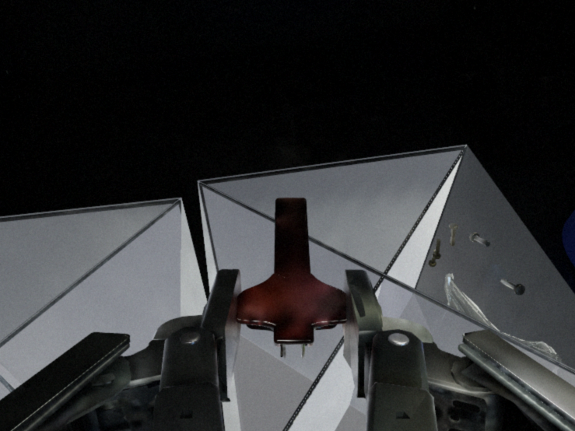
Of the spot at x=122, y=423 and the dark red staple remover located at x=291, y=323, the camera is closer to the spot at x=122, y=423.
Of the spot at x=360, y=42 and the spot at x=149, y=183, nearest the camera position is the spot at x=149, y=183.
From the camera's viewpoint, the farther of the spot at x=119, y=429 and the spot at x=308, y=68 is the spot at x=308, y=68.
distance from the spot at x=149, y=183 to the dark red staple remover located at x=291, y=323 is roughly 14.0 inches
